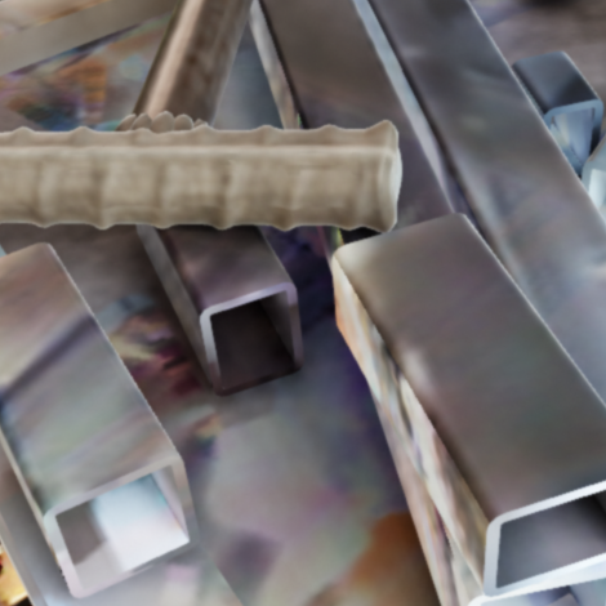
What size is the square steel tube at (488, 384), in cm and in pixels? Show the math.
True span ≈ 6.4 cm
Edge pixels: (402, 228), (587, 565)
Apparent span = sqrt((587 - 402)^2 + (565 - 228)^2) = 384 px
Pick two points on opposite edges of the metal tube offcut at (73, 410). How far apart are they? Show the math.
True span ≈ 2.4 cm
Edge pixels: (1, 444), (135, 382)
Apparent span = sqrt((135 - 1)^2 + (444 - 382)^2) = 148 px
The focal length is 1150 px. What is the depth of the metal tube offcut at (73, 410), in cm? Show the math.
Distance = focal length * true span / apparent span = 1150 * 2.4 / 148 = 18.6 cm
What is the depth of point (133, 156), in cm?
22.3
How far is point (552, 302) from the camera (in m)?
0.21
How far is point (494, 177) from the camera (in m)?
0.23
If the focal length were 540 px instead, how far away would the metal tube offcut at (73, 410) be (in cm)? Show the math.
Distance = focal length * true span / apparent span = 540 * 2.4 / 148 = 8.8 cm
